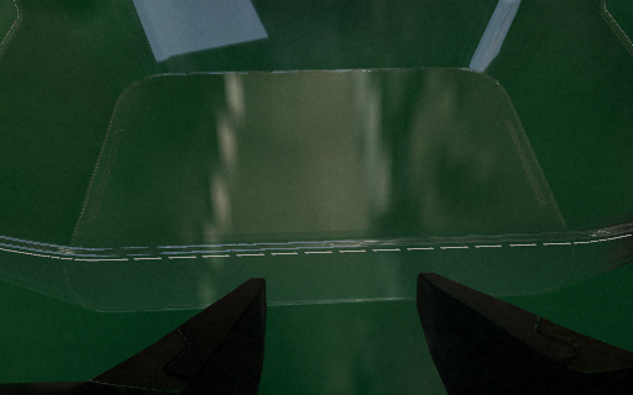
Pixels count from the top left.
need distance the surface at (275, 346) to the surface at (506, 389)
10.6 centimeters
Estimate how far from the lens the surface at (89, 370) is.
14.8 centimeters
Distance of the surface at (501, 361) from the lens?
6.5 centimeters
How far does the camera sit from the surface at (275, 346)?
15.4 centimeters
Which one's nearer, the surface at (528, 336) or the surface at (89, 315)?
the surface at (528, 336)
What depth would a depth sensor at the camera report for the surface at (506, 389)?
6.4 centimeters
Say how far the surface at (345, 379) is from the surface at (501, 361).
9.5 centimeters
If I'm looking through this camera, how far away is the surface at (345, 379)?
14.8 centimeters
